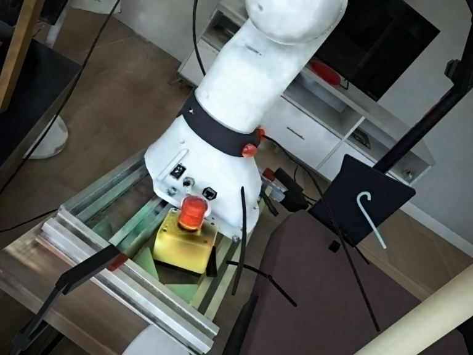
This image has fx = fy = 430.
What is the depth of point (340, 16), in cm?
59.7
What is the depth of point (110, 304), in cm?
52.2
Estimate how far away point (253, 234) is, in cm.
80.5
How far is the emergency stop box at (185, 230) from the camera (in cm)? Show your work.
Real size ≈ 10.8 cm
Endpoints: (185, 197), (185, 273)
Apparent size = 273 − 197 = 76 px
Depth = focal length × real size / apparent size = 430 × 10.8 / 76 = 61.1 cm
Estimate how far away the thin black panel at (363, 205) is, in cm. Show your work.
Real size ≈ 13.4 cm
Endpoints: (328, 186), (387, 218)
Apparent size = √((387 − 328)² + (218 − 186)²) = 67 px
Depth = focal length × real size / apparent size = 430 × 13.4 / 67 = 86.0 cm
